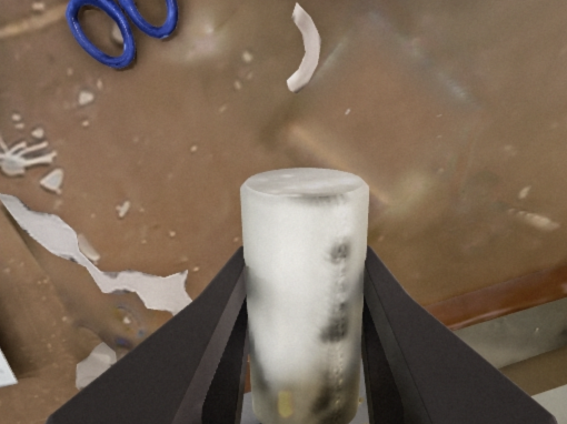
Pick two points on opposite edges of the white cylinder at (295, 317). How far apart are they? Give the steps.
Real size: about 3.1 cm
Endpoints: (248, 318), (362, 316)
Size in pixels = sqrt((362 - 248)^2 + (318 - 316)^2) = 114 px
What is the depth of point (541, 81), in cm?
22.4
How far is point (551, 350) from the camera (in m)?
0.707
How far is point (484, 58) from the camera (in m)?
0.220
